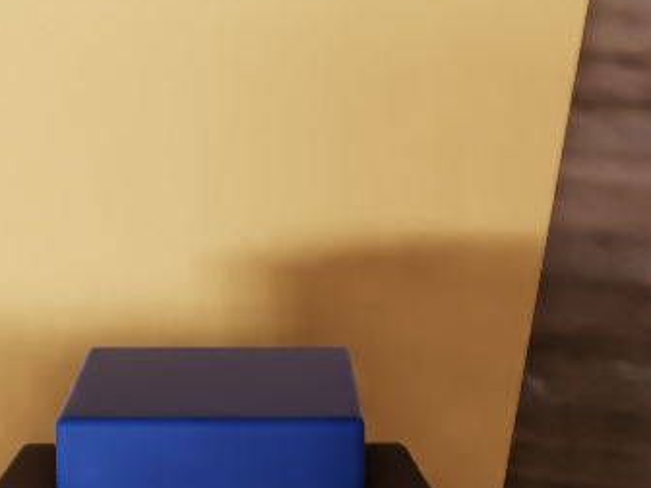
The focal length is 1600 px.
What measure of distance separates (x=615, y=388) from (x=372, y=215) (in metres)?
0.035

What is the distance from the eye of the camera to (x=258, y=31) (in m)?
0.173

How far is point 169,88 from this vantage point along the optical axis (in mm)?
174

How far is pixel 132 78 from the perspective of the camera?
0.174 meters

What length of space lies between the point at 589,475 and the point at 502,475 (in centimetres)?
1.1

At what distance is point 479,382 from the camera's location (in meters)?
0.182

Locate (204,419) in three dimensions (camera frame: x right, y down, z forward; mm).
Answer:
(-10, 14, 128)

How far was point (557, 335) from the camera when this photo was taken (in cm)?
18.3

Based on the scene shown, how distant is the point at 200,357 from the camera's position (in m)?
0.147

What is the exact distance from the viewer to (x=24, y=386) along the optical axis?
7.06 inches

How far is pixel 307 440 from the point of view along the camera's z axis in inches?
5.03

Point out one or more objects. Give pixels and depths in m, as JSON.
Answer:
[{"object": "blue block", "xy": [198, 450], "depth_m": 0.128}]

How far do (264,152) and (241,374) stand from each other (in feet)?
0.134

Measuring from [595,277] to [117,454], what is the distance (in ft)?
0.242

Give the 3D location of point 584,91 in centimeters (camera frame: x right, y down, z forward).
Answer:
(2.8, -1.7, 17.8)
